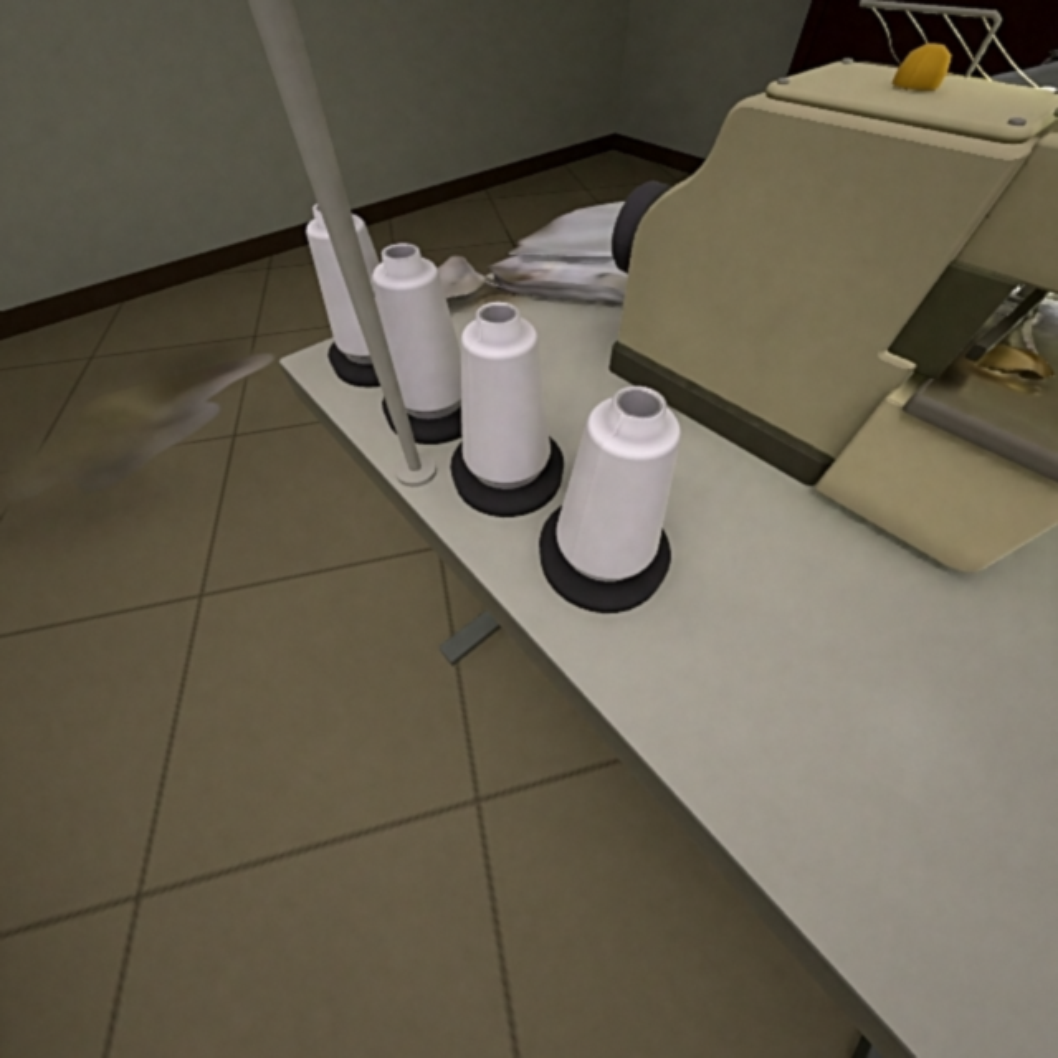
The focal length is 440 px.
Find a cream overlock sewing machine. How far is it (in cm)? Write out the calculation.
Location: (799, 205)
Opposite edges: (734, 107), (947, 365)
Span in the image = sqrt((947 - 734)^2 + (365 - 107)^2) = 335 px
True span: about 18.5 cm
Depth = focal length * true span / span in the image = 440 * 18.5 / 335 = 24.3 cm
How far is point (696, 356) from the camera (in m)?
0.347
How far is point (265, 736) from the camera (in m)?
0.918
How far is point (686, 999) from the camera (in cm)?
69.3
